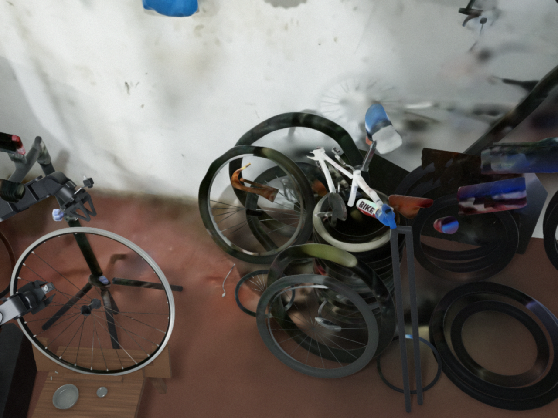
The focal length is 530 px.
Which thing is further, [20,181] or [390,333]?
[390,333]

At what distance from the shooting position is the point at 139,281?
2.601m

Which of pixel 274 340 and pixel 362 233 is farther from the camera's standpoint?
pixel 274 340

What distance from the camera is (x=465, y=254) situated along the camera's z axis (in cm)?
284.4

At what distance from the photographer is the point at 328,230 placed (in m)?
2.272

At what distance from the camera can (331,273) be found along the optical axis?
2416 millimetres

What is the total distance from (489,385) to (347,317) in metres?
0.699

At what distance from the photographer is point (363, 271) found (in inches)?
85.92

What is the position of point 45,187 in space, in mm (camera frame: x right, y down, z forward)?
(-816, -77, 1848)

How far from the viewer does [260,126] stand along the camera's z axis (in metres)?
2.684

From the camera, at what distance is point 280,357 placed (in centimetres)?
247.2

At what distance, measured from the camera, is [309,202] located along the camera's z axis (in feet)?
8.842

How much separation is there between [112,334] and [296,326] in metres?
0.874

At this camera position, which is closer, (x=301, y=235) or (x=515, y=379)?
(x=515, y=379)

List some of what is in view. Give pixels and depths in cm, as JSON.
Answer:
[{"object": "grey wheel", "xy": [317, 371], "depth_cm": 245.0}, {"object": "black bicycle wheel", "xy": [293, 167], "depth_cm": 267.2}, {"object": "tyre", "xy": [462, 374], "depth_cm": 235.6}]

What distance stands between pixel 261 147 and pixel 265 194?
269mm

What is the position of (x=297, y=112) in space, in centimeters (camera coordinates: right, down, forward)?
(9.2, -47.7, 261.3)

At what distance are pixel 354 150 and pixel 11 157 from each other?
1.528 m
